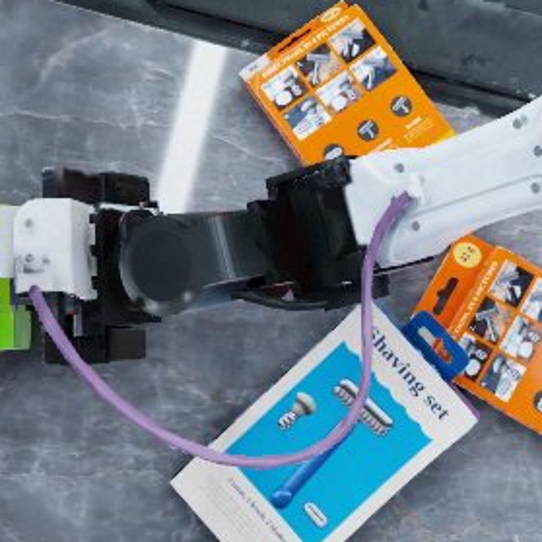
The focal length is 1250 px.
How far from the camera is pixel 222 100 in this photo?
3.060 ft

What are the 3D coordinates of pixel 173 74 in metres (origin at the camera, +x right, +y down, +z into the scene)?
(-0.073, -0.147, 0.935)

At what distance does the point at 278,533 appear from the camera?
2.895 feet

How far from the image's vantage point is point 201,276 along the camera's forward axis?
68.7 centimetres

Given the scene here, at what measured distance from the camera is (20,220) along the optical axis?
731 millimetres

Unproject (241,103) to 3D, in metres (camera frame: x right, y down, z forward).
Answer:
(-0.022, -0.125, 0.932)

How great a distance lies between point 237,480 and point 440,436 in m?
0.143

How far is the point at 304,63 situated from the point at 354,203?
0.237 metres

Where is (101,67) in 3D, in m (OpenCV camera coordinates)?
(-0.127, -0.153, 0.937)

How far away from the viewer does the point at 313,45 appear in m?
0.907

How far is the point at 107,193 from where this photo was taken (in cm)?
82.7

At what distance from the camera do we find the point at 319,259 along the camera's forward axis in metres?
0.730

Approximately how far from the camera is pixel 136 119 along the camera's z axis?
93.4cm

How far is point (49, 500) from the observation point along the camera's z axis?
92.4cm
